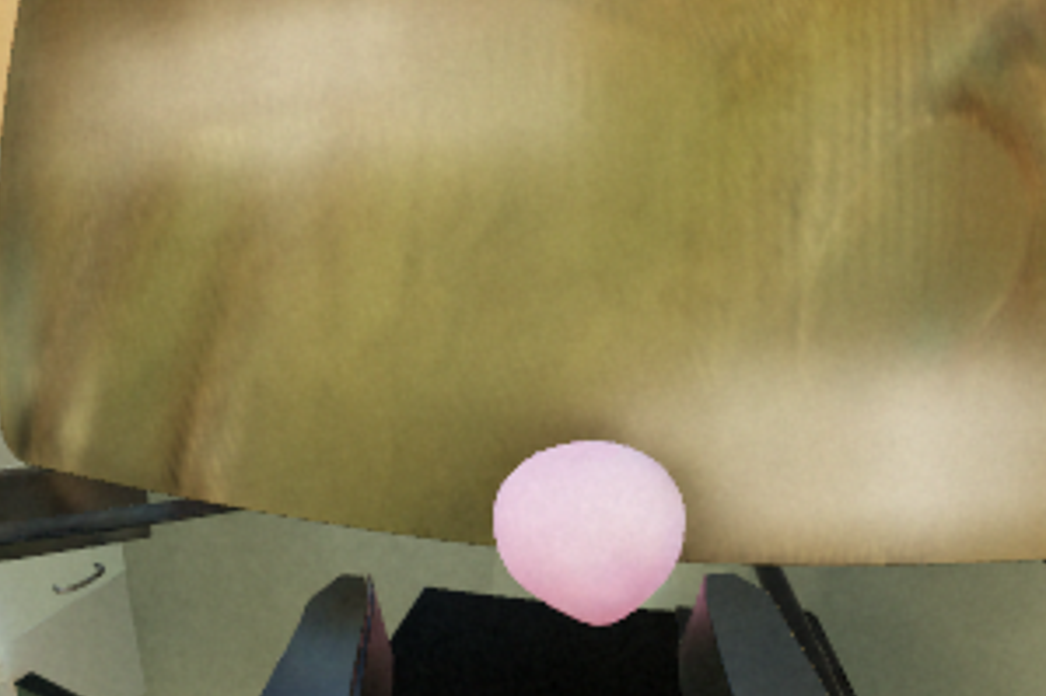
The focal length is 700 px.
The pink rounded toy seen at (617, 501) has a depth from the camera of five inches.
